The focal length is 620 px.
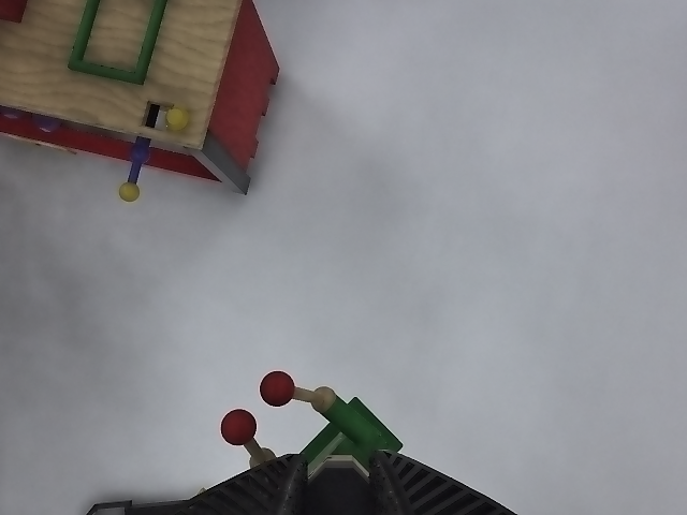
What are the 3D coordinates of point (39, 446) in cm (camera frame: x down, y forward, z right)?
(10.2, 33.2, -16.4)

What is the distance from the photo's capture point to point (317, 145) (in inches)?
13.43

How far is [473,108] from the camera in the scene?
0.338 metres

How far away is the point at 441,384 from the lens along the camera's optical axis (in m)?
0.322

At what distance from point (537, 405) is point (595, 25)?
0.209 meters

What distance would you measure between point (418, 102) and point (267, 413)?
0.615 ft

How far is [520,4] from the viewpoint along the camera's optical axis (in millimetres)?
343

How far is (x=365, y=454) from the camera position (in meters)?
0.155

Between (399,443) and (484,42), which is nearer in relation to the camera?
(399,443)

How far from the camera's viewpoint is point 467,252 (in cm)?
32.9

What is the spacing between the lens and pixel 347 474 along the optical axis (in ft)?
0.407

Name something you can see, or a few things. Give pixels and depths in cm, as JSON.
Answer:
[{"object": "yellow ball", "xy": [129, 194], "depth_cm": 24.3}]

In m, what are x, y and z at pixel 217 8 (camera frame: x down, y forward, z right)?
(-0.096, 0.237, -0.048)

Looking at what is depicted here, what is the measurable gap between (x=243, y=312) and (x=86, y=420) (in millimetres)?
102

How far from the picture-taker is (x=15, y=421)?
334 mm

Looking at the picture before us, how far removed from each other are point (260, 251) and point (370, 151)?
0.268ft

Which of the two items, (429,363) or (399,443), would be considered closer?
(399,443)

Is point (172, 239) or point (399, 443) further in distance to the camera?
point (172, 239)
